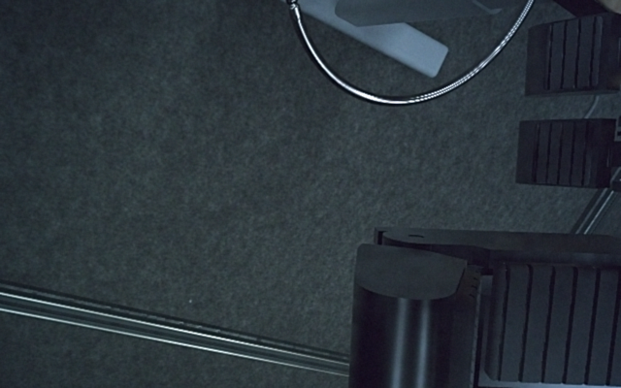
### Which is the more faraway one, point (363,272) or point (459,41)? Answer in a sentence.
Point (459,41) is further away.

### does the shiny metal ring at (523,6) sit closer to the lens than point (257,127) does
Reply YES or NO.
YES

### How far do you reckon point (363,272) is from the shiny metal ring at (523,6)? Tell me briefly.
About 12.2 cm.

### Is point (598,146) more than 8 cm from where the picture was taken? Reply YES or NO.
YES

